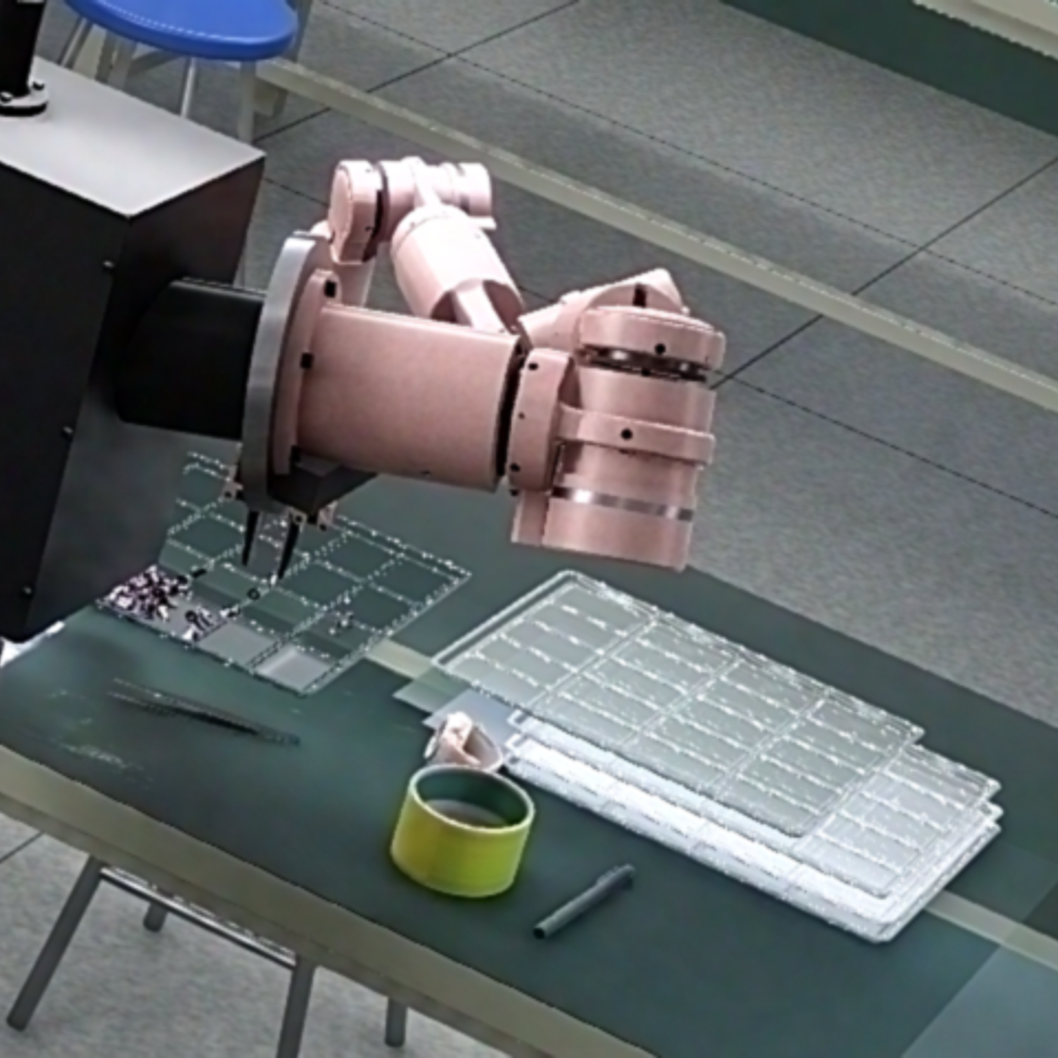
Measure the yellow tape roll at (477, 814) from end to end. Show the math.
True size ≈ 8.4 cm
Edge pixels: (401, 812), (521, 848)
Size in pixels = √((521 − 401)² + (848 − 812)²) = 125 px
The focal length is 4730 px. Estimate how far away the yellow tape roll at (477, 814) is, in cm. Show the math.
Depth = focal length × true size / size in pixels = 4730 × 8.4 / 125 = 317.9 cm
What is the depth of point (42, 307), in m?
2.709
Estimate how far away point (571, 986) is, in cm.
307.4
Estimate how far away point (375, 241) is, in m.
3.253
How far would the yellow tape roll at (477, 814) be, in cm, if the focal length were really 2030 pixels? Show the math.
Depth = focal length × true size / size in pixels = 2030 × 8.4 / 125 = 136.4 cm
